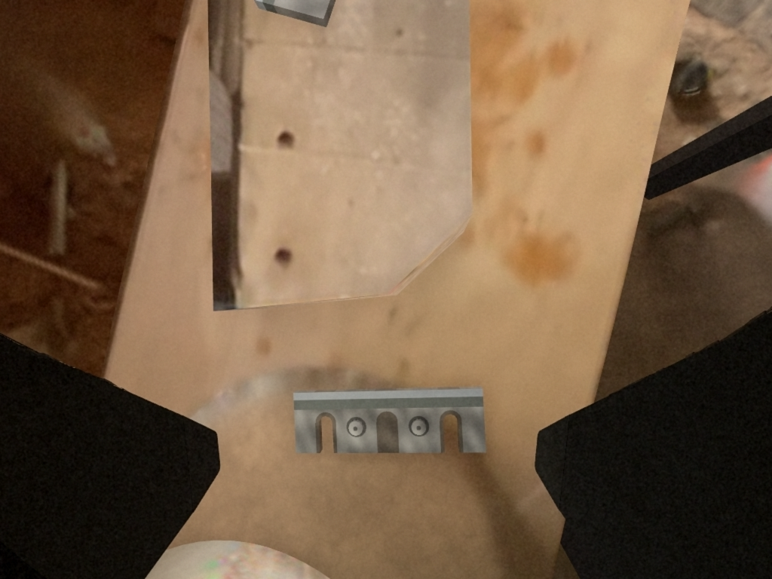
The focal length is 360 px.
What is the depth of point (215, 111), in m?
0.136
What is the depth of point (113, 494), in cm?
6.1
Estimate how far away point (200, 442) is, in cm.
8.8
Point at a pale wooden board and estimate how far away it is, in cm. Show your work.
Pixel: (379, 157)
Endpoints: (210, 155), (471, 151)
Size in pixels = sqrt((471 - 210)^2 + (155 - 151)^2) = 261 px
Actual size: about 9.7 cm
Depth = focal length * actual size / size in pixels = 360 * 9.7 / 261 = 13.4 cm
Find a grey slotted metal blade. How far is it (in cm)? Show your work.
Pixel: (403, 427)
Endpoints: (294, 423), (483, 419)
Size in pixels = sqrt((483 - 294)^2 + (423 - 419)^2) = 189 px
Actual size: about 8.5 cm
Depth = focal length * actual size / size in pixels = 360 * 8.5 / 189 = 16.2 cm
